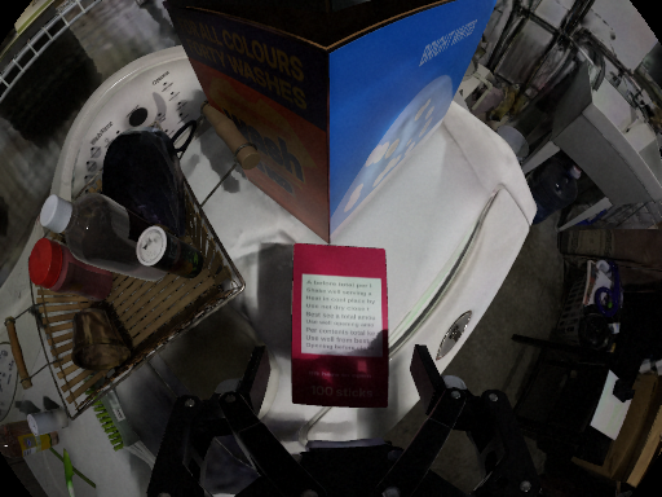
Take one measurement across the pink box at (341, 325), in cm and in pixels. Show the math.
Real span ≈ 6.6 cm
Opposite edges: (290, 325), (387, 325)
Apparent span = 387 - 290 = 97 px
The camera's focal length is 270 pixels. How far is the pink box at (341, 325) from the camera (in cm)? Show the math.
Distance from the camera = focal length · real span / apparent span = 270 · 6.6 / 97 = 18.4 cm
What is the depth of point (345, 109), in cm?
13.4
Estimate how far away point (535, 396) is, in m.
1.057
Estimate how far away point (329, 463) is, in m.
0.075
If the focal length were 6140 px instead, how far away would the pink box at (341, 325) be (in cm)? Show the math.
Distance from the camera = focal length · real span / apparent span = 6140 · 6.6 / 97 = 417.8 cm
